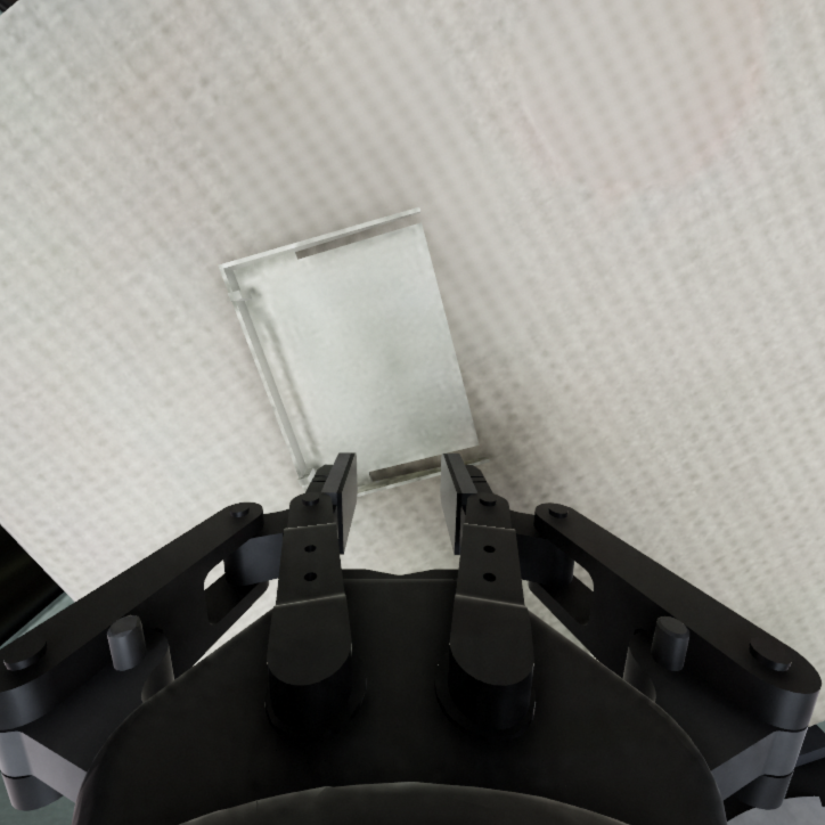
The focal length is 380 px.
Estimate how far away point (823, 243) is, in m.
0.20
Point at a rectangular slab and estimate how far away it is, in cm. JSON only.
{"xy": [367, 325], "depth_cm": 20.6}
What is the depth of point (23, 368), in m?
0.21
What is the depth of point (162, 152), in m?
0.19
